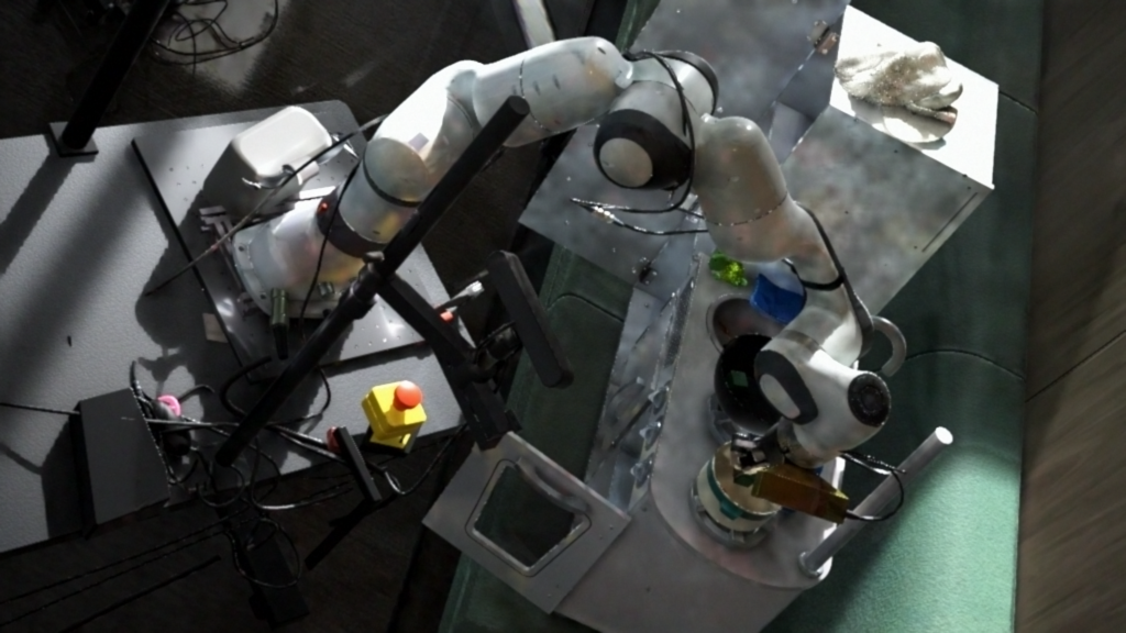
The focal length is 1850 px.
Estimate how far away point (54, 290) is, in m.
2.461
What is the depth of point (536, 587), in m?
2.919
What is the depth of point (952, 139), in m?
2.838
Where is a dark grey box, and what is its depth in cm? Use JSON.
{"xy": [127, 468], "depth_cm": 232.3}
